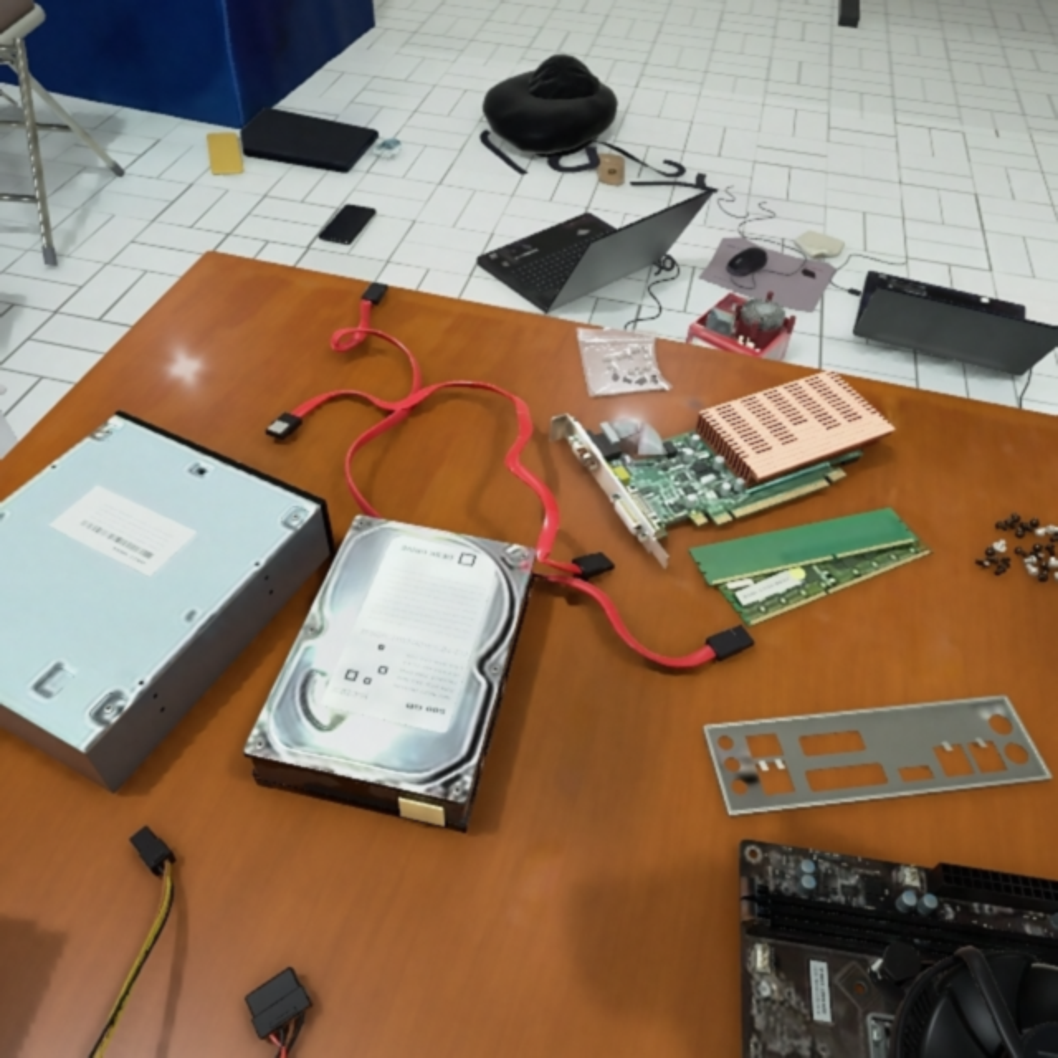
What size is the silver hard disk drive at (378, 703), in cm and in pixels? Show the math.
Actual size ≈ 14.8 cm
Endpoints: (351, 806), (427, 527)
Size in pixels = √((427 - 351)² + (806 - 527)²) = 289 px
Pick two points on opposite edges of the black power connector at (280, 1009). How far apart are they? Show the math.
Actual size ≈ 2.3 cm
Endpoints: (263, 983), (297, 1034)
Size in pixels = √((297 - 263)² + (1034 - 983)²) = 61 px
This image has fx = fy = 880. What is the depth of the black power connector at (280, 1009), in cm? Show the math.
Depth = focal length × actual size / size in pixels = 880 × 2.3 / 61 = 33.2 cm
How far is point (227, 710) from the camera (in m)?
0.43
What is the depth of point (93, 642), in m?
0.41
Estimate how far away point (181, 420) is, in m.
0.57
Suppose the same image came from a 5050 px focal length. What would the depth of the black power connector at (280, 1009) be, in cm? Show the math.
Depth = focal length × actual size / size in pixels = 5050 × 2.3 / 61 = 190.4 cm
